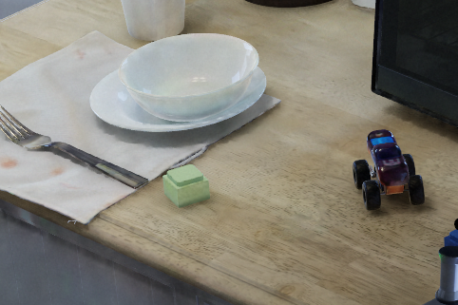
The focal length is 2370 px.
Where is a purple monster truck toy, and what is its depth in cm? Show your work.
Pixel: (391, 164)
Endpoints: (352, 174), (415, 165)
Span in pixels = √((415 - 352)² + (174 - 165)²) = 64 px
Actual span ≈ 5.7 cm
Depth = focal length × actual span / span in pixels = 2370 × 5.7 / 64 = 211.1 cm
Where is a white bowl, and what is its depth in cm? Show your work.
Pixel: (164, 81)
Endpoints: (127, 89), (258, 63)
Span in pixels = √((258 - 127)² + (89 - 63)²) = 134 px
Actual span ≈ 13.0 cm
Depth = focal length × actual span / span in pixels = 2370 × 13.0 / 134 = 229.9 cm
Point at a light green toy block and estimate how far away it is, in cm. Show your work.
Pixel: (185, 185)
Endpoints: (180, 167), (191, 204)
Span in pixels = √((191 - 180)² + (204 - 167)²) = 39 px
Actual span ≈ 3.6 cm
Depth = focal length × actual span / span in pixels = 2370 × 3.6 / 39 = 218.8 cm
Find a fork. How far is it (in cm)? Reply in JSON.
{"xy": [92, 160], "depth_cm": 221.4}
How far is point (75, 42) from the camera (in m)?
2.464
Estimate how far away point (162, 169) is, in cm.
219.8
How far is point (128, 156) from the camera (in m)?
2.229
